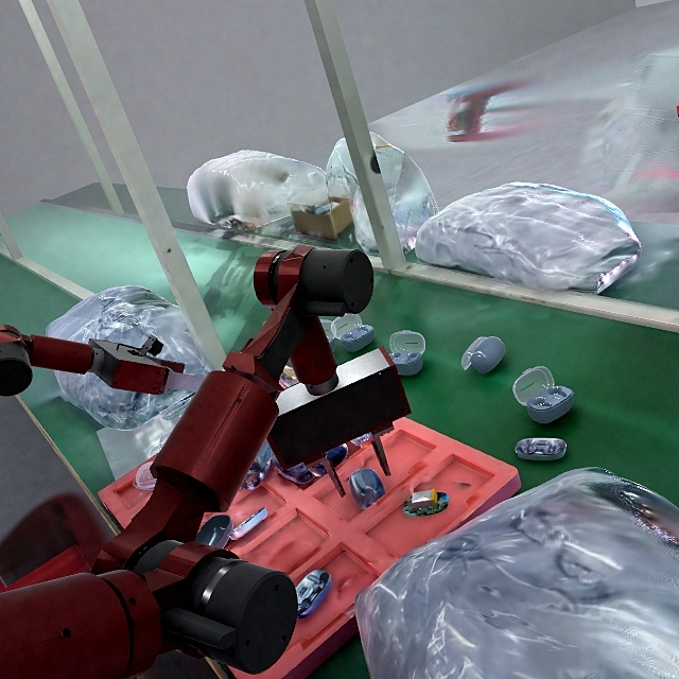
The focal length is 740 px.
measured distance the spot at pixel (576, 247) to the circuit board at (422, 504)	640 mm
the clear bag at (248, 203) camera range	2320 mm
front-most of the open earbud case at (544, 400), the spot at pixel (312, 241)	the open earbud case at (544, 400)
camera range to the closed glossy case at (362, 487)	885 mm
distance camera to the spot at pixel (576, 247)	1277 mm
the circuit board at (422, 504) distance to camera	839 mm
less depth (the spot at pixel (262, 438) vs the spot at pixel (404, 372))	the spot at pixel (262, 438)
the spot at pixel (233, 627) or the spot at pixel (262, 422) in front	the spot at pixel (233, 627)
